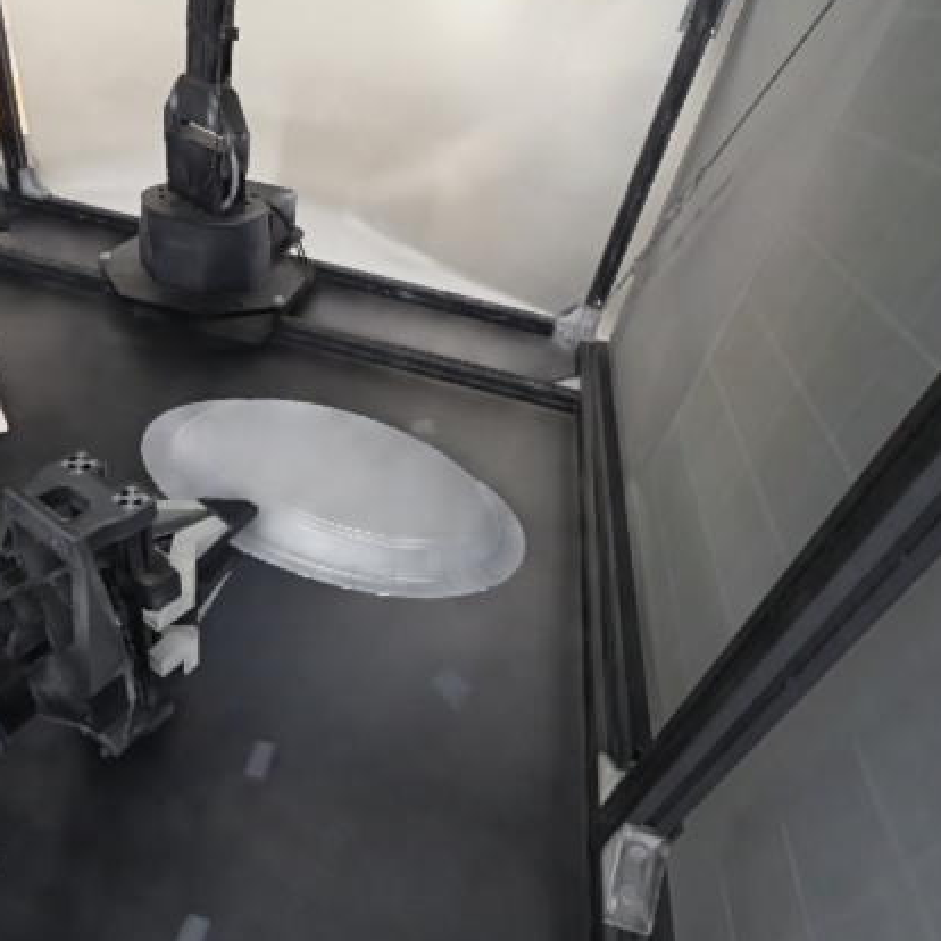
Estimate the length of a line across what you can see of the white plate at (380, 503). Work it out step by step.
Physical span: about 25.7 cm
Edges: (145, 433), (522, 559)
Span in the image = sqrt((522 - 145)^2 + (559 - 433)^2) = 397 px
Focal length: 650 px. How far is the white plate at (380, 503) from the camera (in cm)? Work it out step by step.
Depth = focal length * physical span / span in the image = 650 * 25.7 / 397 = 42.1 cm
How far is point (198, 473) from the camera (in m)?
0.373
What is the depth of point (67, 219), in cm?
84.6
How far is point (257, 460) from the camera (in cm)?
39.5
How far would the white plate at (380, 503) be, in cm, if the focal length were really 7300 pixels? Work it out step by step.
Depth = focal length * physical span / span in the image = 7300 * 25.7 / 397 = 472.6 cm
